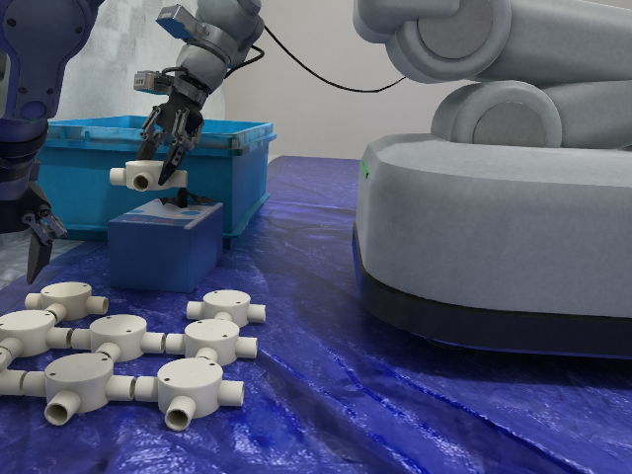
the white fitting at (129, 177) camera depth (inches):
33.0
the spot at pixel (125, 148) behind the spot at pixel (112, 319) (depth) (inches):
15.8
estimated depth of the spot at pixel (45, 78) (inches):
14.5
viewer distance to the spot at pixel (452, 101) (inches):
34.6
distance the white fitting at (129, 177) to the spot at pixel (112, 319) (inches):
8.8
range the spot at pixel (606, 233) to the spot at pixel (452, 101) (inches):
13.4
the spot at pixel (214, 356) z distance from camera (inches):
26.3
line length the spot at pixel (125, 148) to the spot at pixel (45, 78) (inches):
30.7
